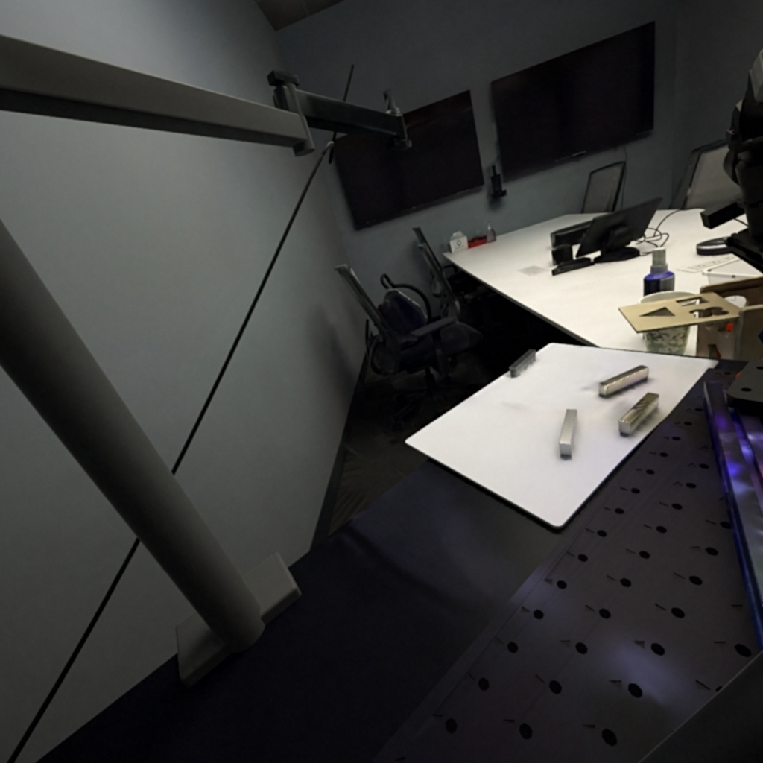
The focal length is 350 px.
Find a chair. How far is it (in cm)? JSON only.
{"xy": [431, 354], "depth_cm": 179.5}
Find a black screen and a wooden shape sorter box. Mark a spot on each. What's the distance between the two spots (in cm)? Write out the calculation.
Black screen: pixel (603, 237), depth ≈ 139.8 cm
Wooden shape sorter box: pixel (749, 318), depth ≈ 47.8 cm
Difference across the image ≈ 63.0 cm
Depth difference = 139.8 − 47.8 = 92.0 cm
Distance = √(difference across the image² + depth difference²) = √(63.0² + 92.0²) = 111.5 cm
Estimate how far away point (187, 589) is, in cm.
22.3
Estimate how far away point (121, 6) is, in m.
1.003
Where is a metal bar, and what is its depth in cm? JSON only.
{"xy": [567, 426], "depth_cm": 33.5}
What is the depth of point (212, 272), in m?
1.123
